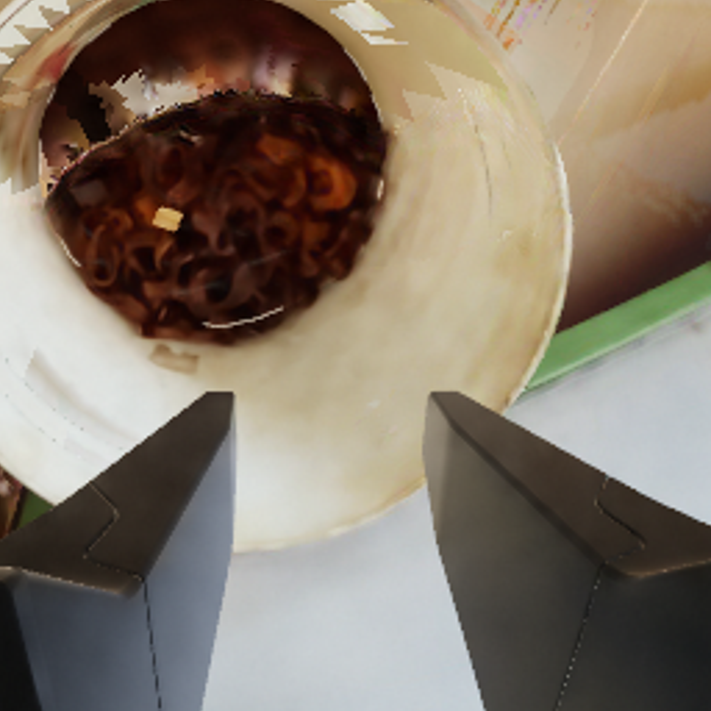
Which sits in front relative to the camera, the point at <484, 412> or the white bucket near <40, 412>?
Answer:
The point at <484, 412>.
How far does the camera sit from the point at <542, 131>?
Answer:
279 mm.
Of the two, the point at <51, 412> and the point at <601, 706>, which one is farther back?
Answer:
The point at <51, 412>.
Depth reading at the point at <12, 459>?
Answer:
294 mm.
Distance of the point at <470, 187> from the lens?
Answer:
358 mm.
